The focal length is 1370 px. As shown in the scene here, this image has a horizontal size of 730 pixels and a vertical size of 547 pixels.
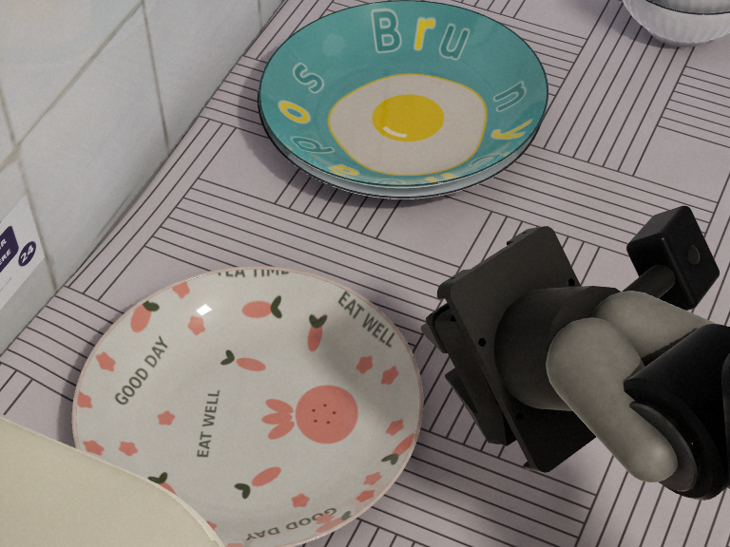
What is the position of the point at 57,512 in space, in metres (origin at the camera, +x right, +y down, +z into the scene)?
(-0.119, 0.093, 0.530)

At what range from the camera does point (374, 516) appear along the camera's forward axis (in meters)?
0.76

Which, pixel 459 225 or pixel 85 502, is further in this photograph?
pixel 459 225

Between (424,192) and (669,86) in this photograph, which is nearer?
(424,192)

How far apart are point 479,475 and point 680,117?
1.108 feet

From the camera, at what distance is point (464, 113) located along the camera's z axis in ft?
3.12

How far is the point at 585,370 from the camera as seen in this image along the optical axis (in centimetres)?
57.0

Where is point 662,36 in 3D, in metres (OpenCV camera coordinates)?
(0.218, -0.174, 1.005)

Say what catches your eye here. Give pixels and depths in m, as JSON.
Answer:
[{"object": "teal fried egg plate", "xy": [446, 117], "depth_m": 0.948}, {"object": "white bowl", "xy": [685, 26], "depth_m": 0.973}]

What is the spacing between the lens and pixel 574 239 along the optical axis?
89.9 cm

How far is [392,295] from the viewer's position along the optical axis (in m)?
0.87

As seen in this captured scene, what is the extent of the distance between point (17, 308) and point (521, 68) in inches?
14.96

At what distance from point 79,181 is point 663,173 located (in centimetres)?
39.3

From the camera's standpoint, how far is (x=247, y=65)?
1.01 m

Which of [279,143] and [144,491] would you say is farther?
[279,143]

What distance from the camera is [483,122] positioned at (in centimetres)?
94.2

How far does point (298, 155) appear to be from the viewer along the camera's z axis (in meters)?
0.89

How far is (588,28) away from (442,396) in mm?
365
